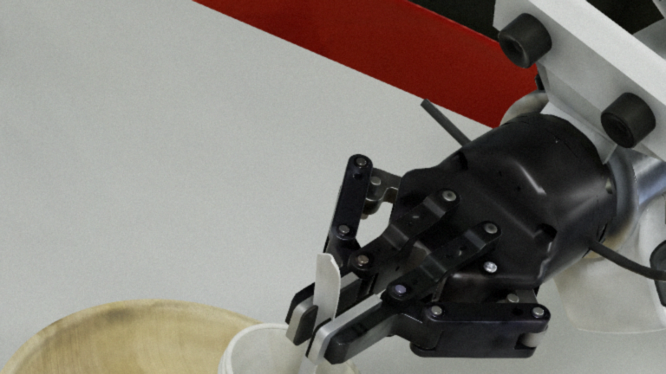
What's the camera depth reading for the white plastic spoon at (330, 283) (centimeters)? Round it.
81 cm

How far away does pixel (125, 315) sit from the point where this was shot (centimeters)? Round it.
99 cm

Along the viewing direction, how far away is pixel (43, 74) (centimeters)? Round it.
124 cm

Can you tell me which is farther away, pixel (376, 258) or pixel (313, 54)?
Pixel (313, 54)

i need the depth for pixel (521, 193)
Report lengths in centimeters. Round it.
88 cm

